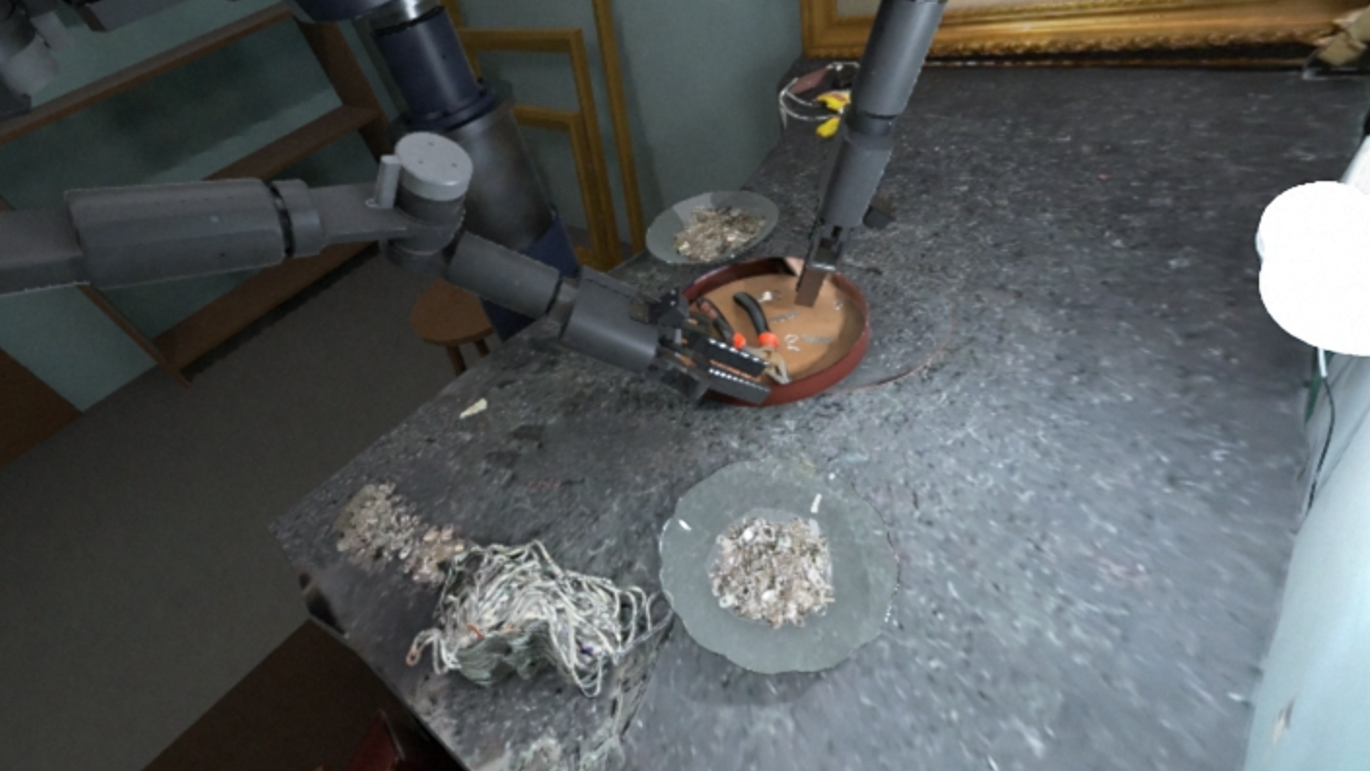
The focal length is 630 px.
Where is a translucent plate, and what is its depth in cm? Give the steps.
Location: (750, 199)
Edges: (650, 227), (775, 227)
Size in the image = 775 - 650 = 125 px
Physical size: about 18.3 cm
Depth = focal length * physical size / size in the image = 630 * 18.3 / 125 = 92.2 cm
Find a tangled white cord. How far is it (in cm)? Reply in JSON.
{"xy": [557, 629], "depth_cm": 48.8}
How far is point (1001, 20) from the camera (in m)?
1.028
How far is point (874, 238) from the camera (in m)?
0.802
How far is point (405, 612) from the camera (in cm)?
58.3
